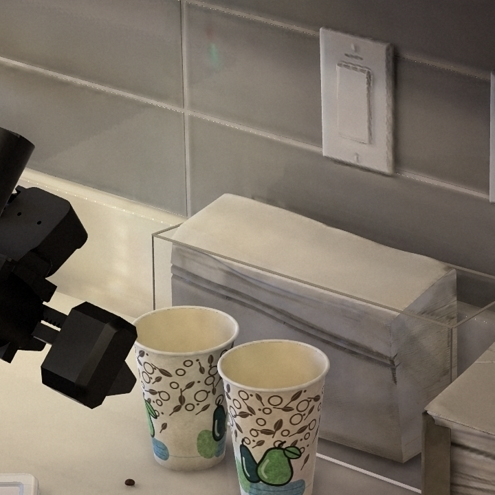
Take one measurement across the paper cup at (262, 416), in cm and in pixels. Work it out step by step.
Physical span: about 7.2 cm
Edge pixels: (229, 416), (320, 416)
Apparent span = 320 - 229 = 91 px
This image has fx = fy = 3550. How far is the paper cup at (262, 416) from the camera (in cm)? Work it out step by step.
Distance = focal length * physical span / apparent span = 3550 * 7.2 / 91 = 280.9 cm
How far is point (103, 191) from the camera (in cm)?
315.3
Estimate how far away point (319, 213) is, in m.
2.99
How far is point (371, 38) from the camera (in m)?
2.88
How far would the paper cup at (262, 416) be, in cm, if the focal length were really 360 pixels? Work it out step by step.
Distance = focal length * physical span / apparent span = 360 * 7.2 / 91 = 28.5 cm
